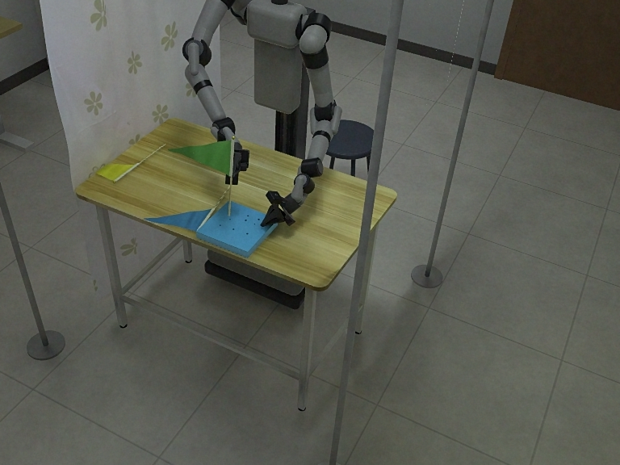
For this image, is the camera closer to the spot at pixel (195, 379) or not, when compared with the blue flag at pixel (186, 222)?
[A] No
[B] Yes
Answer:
[A]
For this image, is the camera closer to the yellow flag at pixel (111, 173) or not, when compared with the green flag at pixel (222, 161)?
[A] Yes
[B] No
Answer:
[B]
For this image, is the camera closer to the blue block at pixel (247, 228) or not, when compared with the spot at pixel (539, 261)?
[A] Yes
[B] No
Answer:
[A]
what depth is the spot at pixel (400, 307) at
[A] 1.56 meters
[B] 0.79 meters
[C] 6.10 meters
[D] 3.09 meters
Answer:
[D]
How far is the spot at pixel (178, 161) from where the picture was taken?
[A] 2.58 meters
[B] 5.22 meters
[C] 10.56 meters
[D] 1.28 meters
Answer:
[A]
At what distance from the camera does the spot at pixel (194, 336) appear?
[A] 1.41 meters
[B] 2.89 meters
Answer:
[B]
